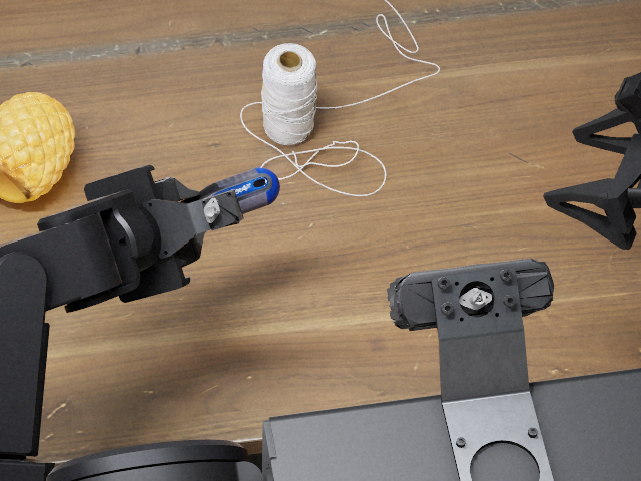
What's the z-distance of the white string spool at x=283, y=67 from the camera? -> 1.79m.
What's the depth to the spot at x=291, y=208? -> 1.82m.
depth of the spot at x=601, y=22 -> 1.97m.
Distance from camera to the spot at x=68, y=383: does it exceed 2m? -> No.
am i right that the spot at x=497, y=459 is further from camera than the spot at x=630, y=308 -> No.
